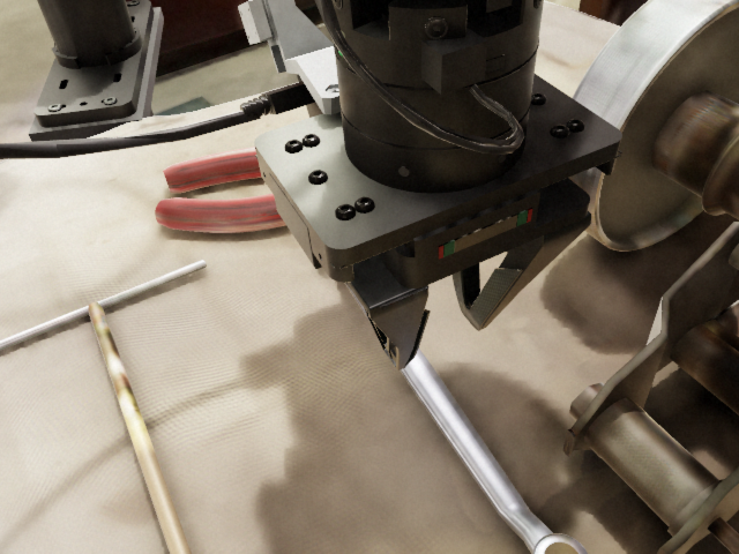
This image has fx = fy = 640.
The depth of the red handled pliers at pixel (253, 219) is 0.360 metres.
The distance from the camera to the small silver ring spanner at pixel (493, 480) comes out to 0.247 metres.
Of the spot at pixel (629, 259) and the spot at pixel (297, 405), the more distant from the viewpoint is the spot at pixel (629, 259).
